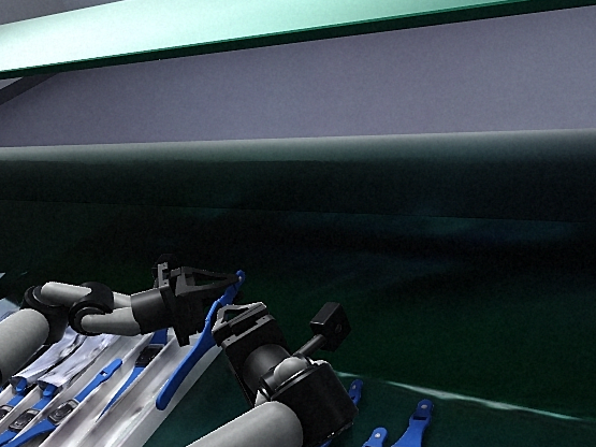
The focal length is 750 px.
What depth does the camera see the blue strap watch located at x=201, y=343 at?
A) 158 centimeters
B) 92 centimeters
-> B
How far off is the blue strap watch located at x=201, y=343 from the whitish packaging located at x=85, y=357?
A) 33 centimeters
B) 59 centimeters
C) 184 centimeters
D) 104 centimeters
-> A
From where this photo was taken, how far away is the whitish packaging located at x=85, y=357?
A) 117 centimeters
B) 68 centimeters
-> A
Please report the distance between the lens and the spot at pixel x=572, y=170.
A) 129 centimeters
B) 60 centimeters
-> A
whats closer to the camera the spot at pixel x=320, y=386 or the spot at pixel x=495, y=421
A) the spot at pixel x=320, y=386
B) the spot at pixel x=495, y=421
-> A
How far into the scene is the spot at pixel x=567, y=176, counting from the camera?
A) 86 centimeters
B) 127 centimeters
C) 188 centimeters
D) 58 centimeters
-> B
How far is the spot at pixel x=366, y=236 from me, looking through this camera?
A) 79 centimeters
B) 363 centimeters
C) 131 centimeters
D) 218 centimeters
-> C
